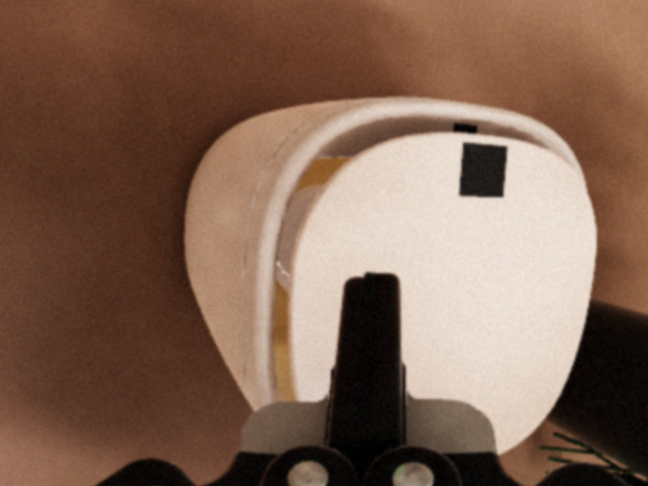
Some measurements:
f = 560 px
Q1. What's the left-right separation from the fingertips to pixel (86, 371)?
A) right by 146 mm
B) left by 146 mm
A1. B)

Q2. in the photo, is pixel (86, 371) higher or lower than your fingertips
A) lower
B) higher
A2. A)

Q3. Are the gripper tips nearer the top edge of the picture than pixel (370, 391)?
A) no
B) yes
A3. B)

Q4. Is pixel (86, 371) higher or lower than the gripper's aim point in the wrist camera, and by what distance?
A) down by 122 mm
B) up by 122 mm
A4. A)

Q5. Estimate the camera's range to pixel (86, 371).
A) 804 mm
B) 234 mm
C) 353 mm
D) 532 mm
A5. B)

